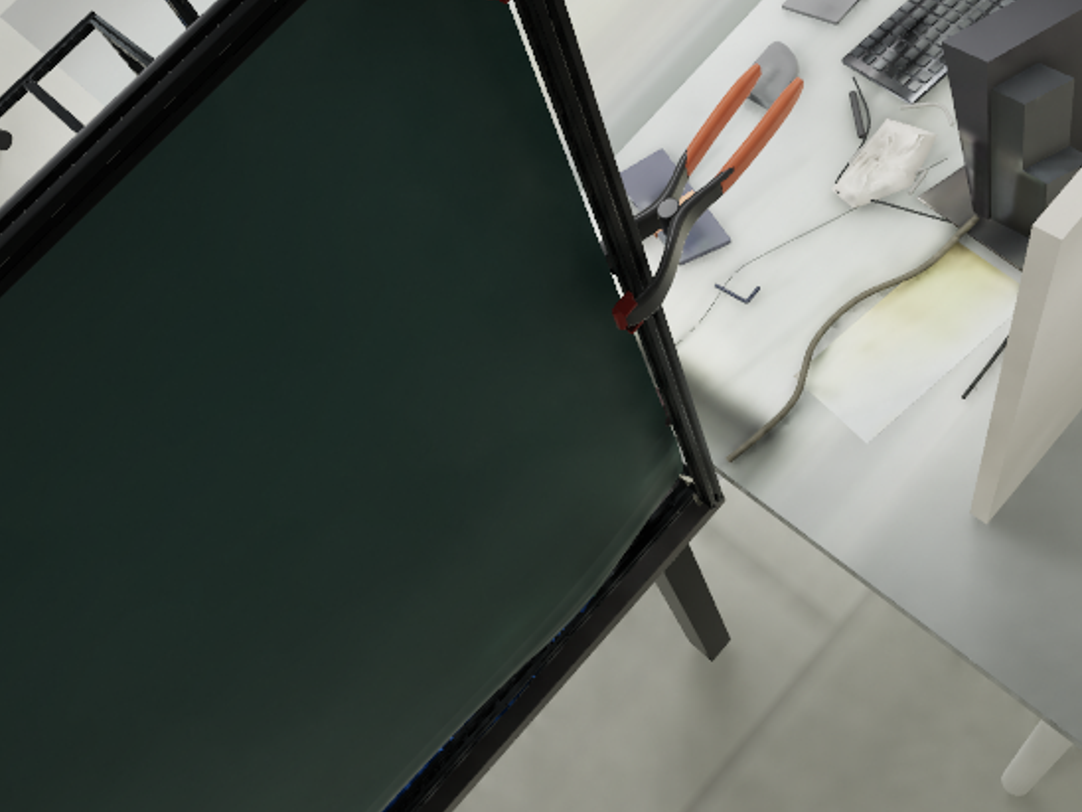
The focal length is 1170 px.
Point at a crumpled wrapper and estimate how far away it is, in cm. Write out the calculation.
Location: (913, 145)
Edges: (854, 207), (917, 128)
Size in the image = sqrt((917 - 854)**2 + (207 - 128)**2) = 101 px
Physical size ~ 13.1 cm
Distance = focal length * physical size / size in the image = 1170 * 13.1 / 101 = 151.8 cm
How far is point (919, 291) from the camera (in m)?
1.416
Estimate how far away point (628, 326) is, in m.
0.922
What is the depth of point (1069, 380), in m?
1.116
